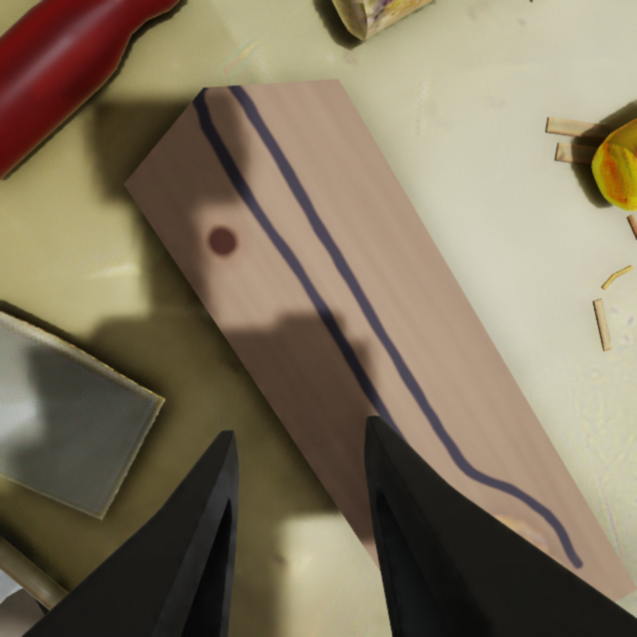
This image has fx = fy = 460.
**Question:** How far are the pincers' tips from the wood shaving seen at (x=606, y=337)? Roughly is fine.
**Answer:** about 0.13 m

**Question:** How far are the pincers' tips from the small tan wood shaving seen at (x=566, y=151)? Roughly is fine.
**Answer:** about 0.14 m

**Question:** How far are the pincers' tips from the surface at (x=421, y=25)? Roughly is fine.
**Answer:** about 0.14 m

